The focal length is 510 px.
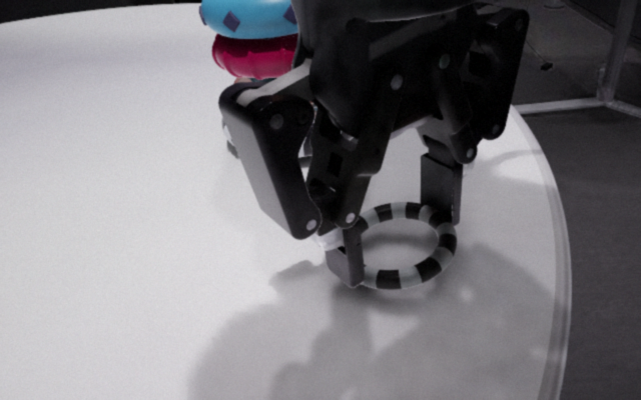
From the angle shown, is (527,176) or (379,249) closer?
(379,249)

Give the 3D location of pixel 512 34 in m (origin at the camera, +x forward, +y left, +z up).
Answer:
(0.222, -0.083, 0.072)

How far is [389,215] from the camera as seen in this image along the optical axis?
27.4cm

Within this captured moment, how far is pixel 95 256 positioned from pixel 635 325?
5.387ft

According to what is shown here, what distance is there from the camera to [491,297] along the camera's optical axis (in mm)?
237

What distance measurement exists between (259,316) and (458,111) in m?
0.13

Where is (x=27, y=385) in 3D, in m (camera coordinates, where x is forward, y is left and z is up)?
(0.220, 0.126, -0.080)

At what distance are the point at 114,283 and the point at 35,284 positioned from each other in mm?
45

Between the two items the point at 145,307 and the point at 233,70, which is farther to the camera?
the point at 233,70

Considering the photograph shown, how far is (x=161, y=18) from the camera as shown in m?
0.70

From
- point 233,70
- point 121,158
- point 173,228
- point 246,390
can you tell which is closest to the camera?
point 246,390

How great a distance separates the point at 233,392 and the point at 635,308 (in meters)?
1.69

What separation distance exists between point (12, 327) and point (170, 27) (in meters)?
0.50

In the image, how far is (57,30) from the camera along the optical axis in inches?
27.26

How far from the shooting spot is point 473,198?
301mm

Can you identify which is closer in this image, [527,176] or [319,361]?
[319,361]

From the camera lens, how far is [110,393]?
0.698 ft

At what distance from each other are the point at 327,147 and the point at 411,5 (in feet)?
0.23

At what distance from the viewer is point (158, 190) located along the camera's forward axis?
339 millimetres

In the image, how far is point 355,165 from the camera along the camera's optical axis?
0.647 feet

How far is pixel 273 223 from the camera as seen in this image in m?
0.30

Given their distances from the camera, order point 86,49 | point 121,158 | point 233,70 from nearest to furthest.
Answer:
1. point 233,70
2. point 121,158
3. point 86,49

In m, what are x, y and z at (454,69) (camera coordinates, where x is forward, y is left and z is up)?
(0.203, -0.053, 0.052)
